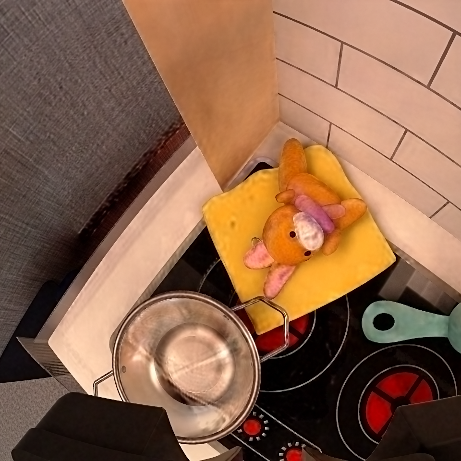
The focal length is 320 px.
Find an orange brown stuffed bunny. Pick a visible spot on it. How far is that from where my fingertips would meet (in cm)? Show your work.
Where the fingertips would meet: at (272, 453), depth ≈ 12.7 cm
Orange brown stuffed bunny: at (295, 226), depth ≈ 19.1 cm
Forward = object depth - fingertip depth = 19.1 - 12.7 = 6.4 cm
Right of the fingertips ≈ 1.5 cm
Down from the fingertips ≈ -10.9 cm
Total distance = √(forward² + right² + down²) = √(6.4² + 1.5² + (-10.9)²) = 12.7 cm
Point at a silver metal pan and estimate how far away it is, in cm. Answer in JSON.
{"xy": [205, 388], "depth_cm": 19.9}
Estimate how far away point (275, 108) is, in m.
0.24
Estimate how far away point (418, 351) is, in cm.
19.5
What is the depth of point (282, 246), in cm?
19.1
